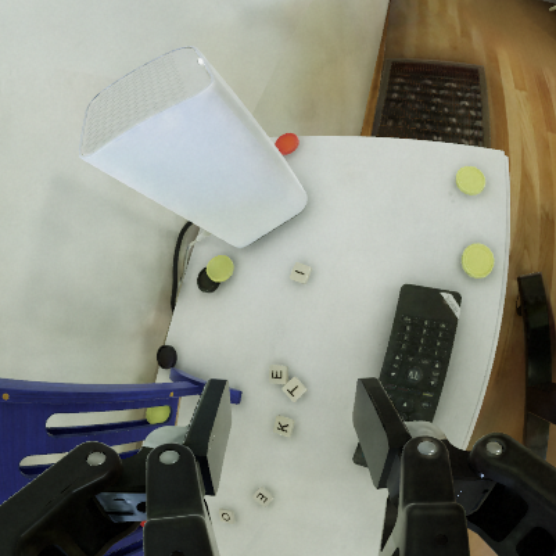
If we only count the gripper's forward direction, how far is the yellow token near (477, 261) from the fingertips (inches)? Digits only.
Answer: 5.0
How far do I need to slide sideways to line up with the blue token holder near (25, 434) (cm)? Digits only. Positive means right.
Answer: -17.3
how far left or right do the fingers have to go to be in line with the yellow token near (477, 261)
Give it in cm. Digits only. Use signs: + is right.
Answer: 17.5
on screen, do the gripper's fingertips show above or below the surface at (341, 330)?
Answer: below
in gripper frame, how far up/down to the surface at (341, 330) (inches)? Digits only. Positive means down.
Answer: 1.4
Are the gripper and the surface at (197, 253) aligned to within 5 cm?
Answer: no
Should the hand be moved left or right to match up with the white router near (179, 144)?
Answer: left
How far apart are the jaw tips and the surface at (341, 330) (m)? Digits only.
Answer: 0.175
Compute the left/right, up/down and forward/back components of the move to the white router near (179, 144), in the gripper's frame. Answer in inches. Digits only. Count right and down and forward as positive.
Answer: [-2.8, -4.6, 3.6]
